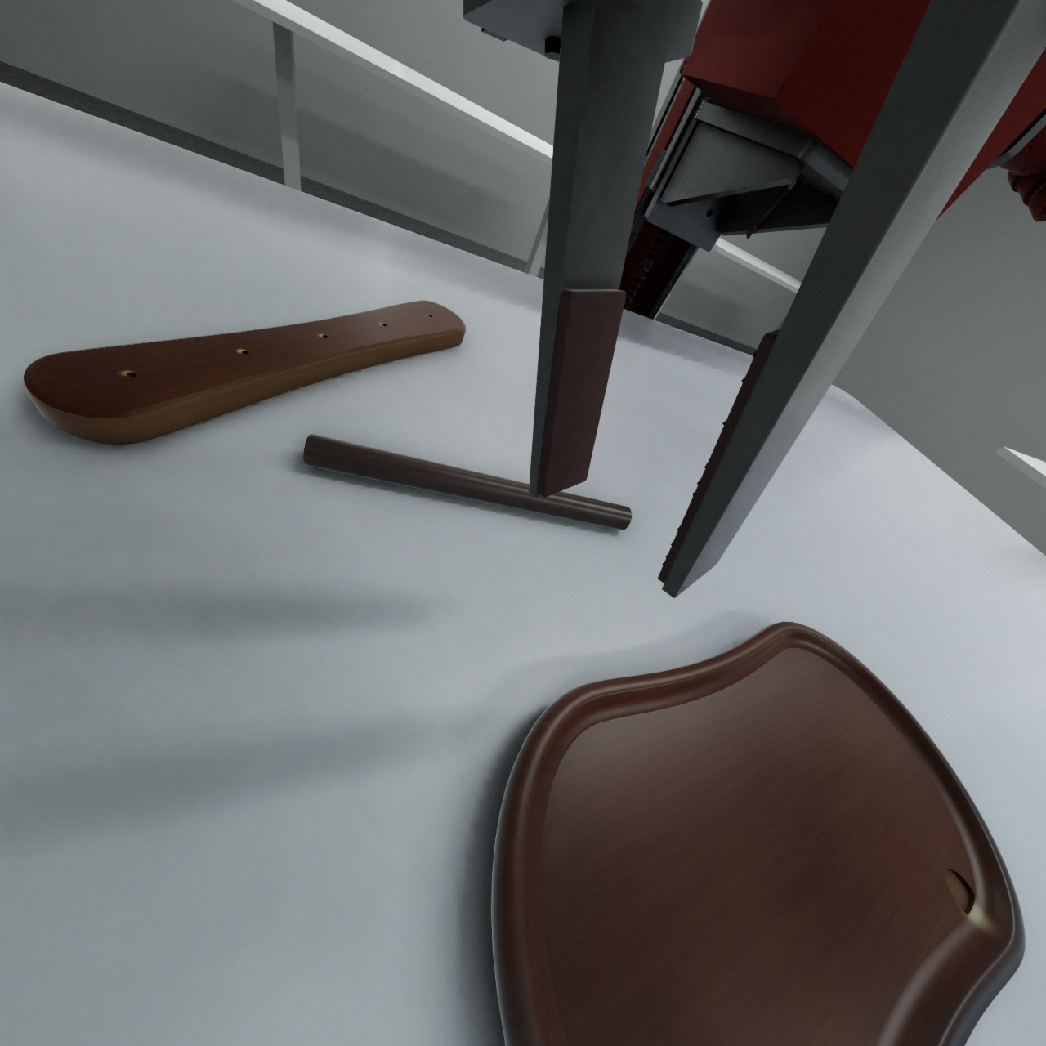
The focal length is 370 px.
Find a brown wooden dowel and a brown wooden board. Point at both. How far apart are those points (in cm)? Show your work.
Brown wooden dowel: pixel (513, 493), depth ≈ 20.0 cm
Brown wooden board: pixel (118, 377), depth ≈ 15.2 cm
Gap in the image plane ≈ 16.7 cm
Depth gap = 20.0 - 15.2 = 4.8 cm
Straight-line distance = sqrt(gap in the image plane^2 + depth gap^2) = sqrt(16.7^2 + 4.8^2) = 17.4 cm
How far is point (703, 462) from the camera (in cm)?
33.9
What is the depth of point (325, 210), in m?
0.375
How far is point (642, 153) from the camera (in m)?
0.076
